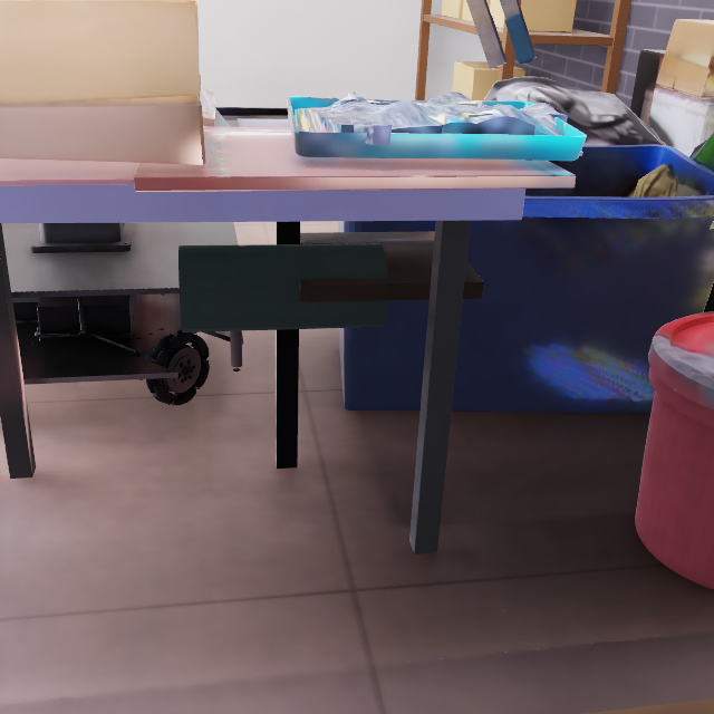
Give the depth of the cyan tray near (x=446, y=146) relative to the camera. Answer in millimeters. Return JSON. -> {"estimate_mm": 826}
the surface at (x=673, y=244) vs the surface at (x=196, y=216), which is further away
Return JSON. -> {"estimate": "surface at (x=673, y=244)"}
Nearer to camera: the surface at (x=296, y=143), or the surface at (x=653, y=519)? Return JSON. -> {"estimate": "surface at (x=296, y=143)"}
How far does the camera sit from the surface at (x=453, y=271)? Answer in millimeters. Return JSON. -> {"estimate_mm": 1040}
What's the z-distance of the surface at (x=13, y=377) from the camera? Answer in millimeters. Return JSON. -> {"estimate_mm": 1281}
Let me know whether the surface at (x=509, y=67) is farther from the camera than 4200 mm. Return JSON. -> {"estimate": false}
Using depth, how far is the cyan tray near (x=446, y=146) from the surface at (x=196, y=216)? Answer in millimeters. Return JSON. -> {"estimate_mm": 305}
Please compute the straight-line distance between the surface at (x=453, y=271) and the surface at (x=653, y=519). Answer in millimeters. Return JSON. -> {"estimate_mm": 509}
